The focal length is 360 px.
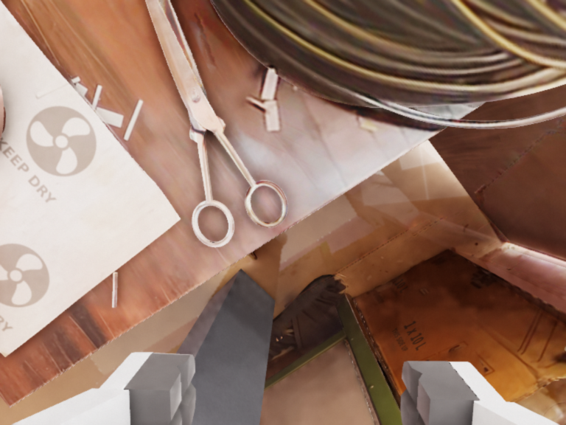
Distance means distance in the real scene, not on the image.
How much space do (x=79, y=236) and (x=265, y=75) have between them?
0.508 ft

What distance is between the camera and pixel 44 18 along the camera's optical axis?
0.214 metres

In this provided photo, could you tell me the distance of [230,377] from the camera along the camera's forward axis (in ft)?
1.898

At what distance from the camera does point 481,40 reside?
0.545ft

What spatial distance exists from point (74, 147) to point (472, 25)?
22.8 cm

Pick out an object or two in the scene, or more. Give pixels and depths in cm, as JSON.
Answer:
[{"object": "metal scissors", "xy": [165, 19], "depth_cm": 20.8}]

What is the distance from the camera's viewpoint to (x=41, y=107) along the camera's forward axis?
217 mm

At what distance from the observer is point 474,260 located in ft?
3.351

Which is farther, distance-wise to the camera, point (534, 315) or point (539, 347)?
point (534, 315)

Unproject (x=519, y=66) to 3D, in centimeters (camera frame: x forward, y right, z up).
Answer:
(17.5, 11.7, 7.2)

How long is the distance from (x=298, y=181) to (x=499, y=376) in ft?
1.673

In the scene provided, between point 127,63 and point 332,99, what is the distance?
12.6 cm

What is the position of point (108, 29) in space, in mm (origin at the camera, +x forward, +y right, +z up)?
(214, -105, 110)

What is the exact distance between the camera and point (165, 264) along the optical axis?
0.231 metres

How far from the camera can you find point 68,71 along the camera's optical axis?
0.217m

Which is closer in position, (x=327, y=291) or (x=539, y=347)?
(x=539, y=347)

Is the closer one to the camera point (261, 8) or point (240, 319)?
point (261, 8)

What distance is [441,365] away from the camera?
8.1 centimetres
